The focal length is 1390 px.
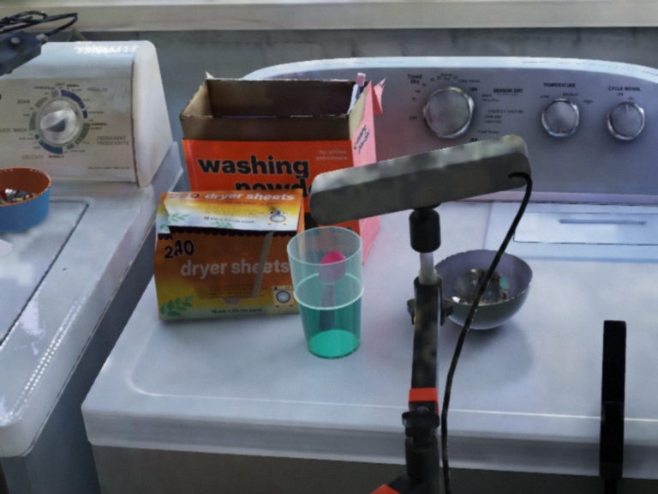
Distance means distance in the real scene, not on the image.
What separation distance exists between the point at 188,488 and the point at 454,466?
320 mm

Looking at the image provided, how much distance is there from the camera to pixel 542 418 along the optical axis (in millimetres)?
1510

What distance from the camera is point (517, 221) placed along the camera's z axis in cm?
104.7

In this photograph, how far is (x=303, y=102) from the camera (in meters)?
1.82

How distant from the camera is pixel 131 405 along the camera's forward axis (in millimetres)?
1591

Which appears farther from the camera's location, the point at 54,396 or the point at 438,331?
the point at 54,396

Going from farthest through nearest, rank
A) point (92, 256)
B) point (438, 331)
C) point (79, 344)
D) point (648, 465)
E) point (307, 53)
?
point (307, 53)
point (92, 256)
point (79, 344)
point (648, 465)
point (438, 331)

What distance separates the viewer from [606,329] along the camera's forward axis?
4.782 feet

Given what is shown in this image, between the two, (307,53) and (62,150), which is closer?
(62,150)

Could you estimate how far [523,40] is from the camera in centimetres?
214.8

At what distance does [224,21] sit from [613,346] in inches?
39.07

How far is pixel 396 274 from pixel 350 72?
327 millimetres

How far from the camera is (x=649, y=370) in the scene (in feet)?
5.17

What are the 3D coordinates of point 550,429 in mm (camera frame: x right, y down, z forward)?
(238, 195, 1493)

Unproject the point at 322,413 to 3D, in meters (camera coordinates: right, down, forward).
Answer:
(-0.007, 0.185, 1.548)

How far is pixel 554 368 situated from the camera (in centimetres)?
159.3

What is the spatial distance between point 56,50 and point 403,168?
1088 mm
